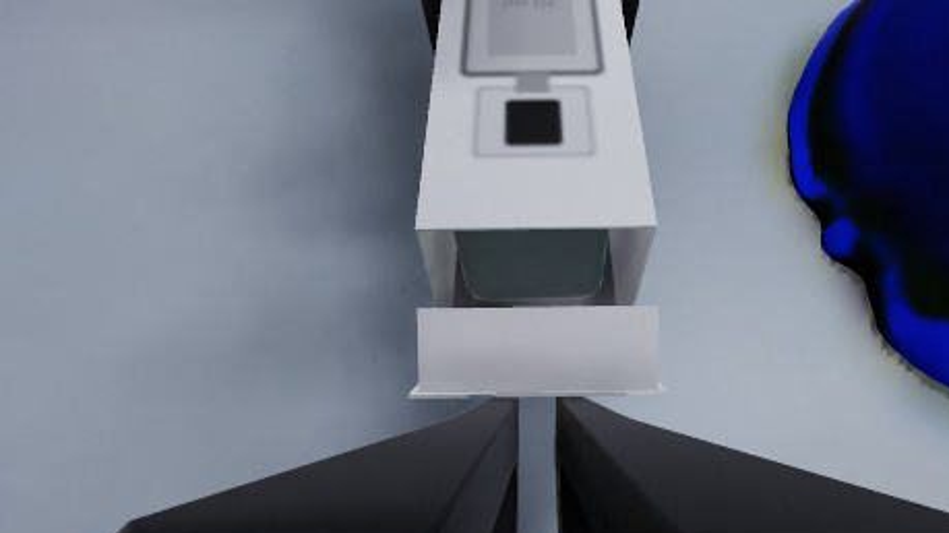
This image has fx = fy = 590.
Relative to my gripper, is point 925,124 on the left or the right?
right

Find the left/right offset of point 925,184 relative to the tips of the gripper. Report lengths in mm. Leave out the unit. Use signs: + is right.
111

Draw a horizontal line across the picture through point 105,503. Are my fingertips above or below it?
above

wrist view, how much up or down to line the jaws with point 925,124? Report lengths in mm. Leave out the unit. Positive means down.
-49

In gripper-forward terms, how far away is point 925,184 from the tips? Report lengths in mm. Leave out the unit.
74

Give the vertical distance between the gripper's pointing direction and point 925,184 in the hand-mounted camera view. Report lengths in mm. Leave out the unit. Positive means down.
-33

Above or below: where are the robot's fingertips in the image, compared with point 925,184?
below

